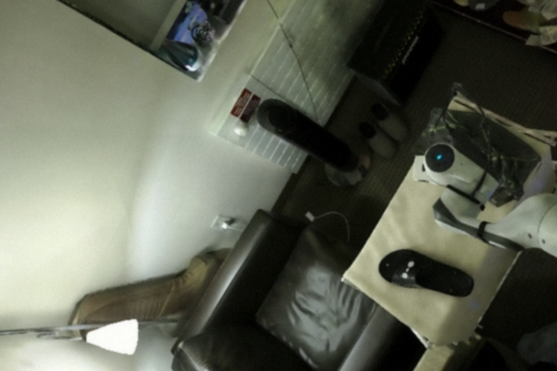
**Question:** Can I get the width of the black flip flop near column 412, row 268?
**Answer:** Approx. 0.3 ft

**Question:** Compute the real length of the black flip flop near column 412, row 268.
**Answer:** Approx. 1.0 ft

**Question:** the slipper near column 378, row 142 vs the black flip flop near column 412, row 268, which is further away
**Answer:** The slipper

